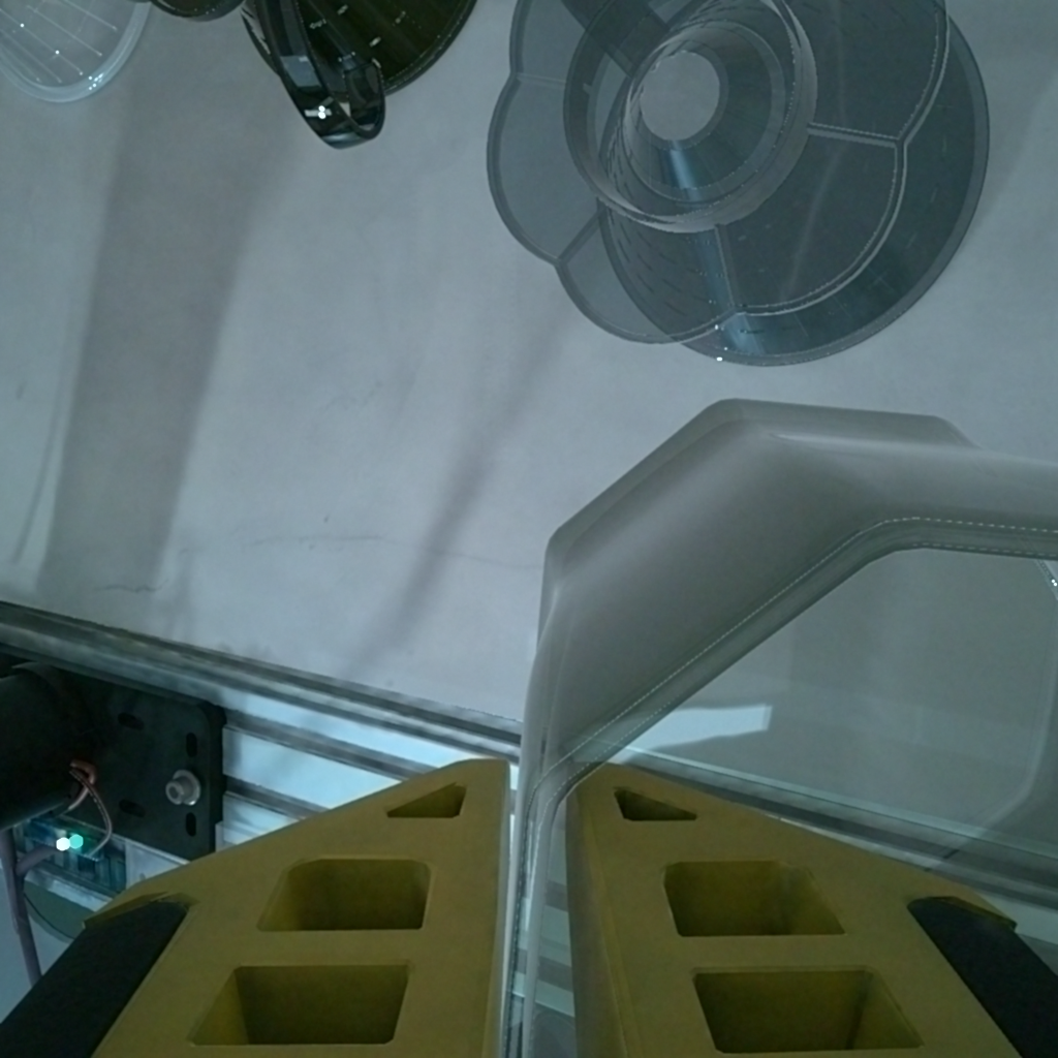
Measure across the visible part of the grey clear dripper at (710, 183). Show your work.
Real size ≈ 12.5 cm
Endpoints: (488, 183), (984, 183)
Size in pixels = 984 - 488 = 496 px
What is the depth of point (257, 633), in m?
0.385
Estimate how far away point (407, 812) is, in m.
0.079
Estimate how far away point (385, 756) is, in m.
0.375
